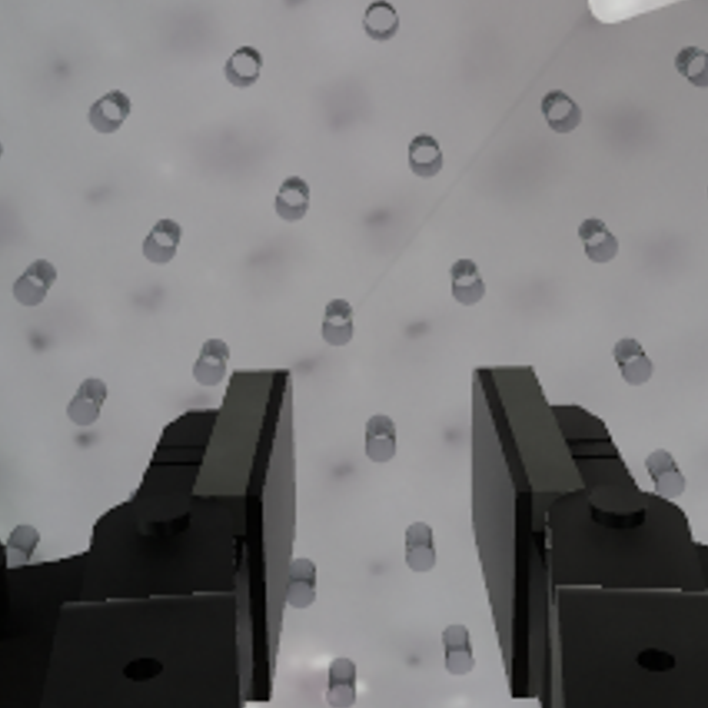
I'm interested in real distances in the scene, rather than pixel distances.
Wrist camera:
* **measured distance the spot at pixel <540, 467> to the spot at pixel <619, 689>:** 4.6 cm
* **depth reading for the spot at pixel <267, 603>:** 12.5 cm
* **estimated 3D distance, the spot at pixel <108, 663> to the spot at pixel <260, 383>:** 6.6 cm
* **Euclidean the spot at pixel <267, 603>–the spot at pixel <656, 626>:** 4.8 cm
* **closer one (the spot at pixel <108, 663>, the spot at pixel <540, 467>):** the spot at pixel <108, 663>
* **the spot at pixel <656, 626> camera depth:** 8.6 cm
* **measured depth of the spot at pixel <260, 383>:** 14.7 cm
